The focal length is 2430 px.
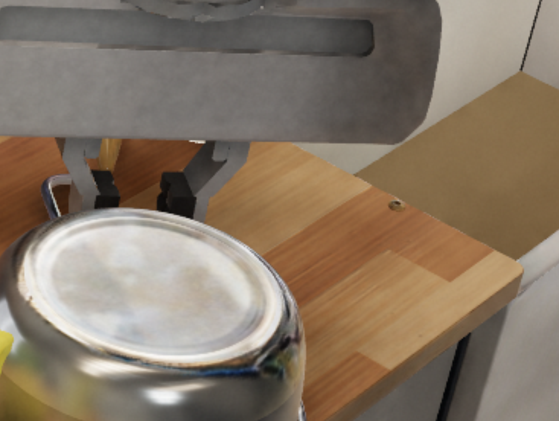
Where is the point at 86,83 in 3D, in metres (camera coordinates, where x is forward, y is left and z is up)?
(0.862, 0.069, 0.045)

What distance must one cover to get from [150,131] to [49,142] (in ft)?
0.367

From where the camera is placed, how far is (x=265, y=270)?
2.755ft

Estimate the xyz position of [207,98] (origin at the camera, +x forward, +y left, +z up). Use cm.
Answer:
(87.9, 2.6, 4.1)

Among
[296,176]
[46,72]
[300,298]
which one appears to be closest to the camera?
[46,72]

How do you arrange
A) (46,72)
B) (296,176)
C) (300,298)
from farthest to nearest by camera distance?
(296,176), (300,298), (46,72)

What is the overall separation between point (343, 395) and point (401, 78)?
0.391 ft

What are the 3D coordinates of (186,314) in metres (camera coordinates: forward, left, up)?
(0.810, 0.031, -0.035)

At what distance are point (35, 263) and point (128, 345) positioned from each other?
5.1cm

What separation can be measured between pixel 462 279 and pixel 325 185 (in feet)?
0.251

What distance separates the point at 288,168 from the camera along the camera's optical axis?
100.2cm

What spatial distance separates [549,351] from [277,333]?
262mm

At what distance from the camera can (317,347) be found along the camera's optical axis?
0.898 meters

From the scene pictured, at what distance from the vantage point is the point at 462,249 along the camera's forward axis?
975 mm

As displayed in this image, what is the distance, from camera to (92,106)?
34.16 inches

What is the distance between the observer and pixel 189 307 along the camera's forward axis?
2.671 feet

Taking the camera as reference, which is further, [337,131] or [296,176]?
[296,176]

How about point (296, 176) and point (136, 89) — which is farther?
point (296, 176)

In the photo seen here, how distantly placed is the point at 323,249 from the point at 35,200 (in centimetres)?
11.5

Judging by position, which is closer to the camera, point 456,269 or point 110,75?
point 110,75

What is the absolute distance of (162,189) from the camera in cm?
92.5

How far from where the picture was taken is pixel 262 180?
38.96 inches

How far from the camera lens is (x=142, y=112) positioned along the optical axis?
0.875m
